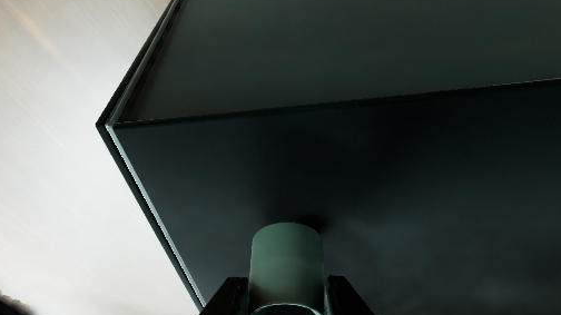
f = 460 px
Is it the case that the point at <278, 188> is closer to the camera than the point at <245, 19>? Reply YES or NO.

YES

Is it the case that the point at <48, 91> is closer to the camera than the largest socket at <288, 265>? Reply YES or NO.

NO

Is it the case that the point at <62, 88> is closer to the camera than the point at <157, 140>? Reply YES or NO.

NO

